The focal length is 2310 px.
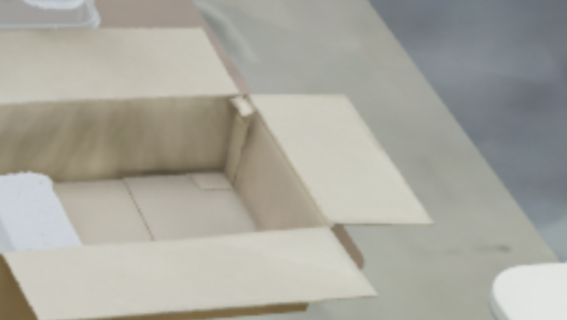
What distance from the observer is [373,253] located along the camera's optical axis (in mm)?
4130

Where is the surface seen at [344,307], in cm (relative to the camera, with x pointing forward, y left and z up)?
(397.2, -10.5, -25.4)

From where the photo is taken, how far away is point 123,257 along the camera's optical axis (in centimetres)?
221.1

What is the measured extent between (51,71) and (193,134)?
17.3 cm

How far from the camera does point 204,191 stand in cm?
252.1

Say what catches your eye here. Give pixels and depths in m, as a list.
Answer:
- light brown cardboard box (265, 196): 2.465 m

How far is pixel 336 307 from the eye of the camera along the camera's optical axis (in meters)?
3.967

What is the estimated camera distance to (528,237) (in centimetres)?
427.3

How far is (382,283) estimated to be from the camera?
405.5 centimetres

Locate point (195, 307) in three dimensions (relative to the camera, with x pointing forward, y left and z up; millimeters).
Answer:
(2156, 82, -138)

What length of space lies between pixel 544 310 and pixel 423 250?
1.684 meters

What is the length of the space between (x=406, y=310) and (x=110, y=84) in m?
1.620

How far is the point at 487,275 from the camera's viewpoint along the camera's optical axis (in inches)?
163.11

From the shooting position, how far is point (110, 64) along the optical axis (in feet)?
8.187
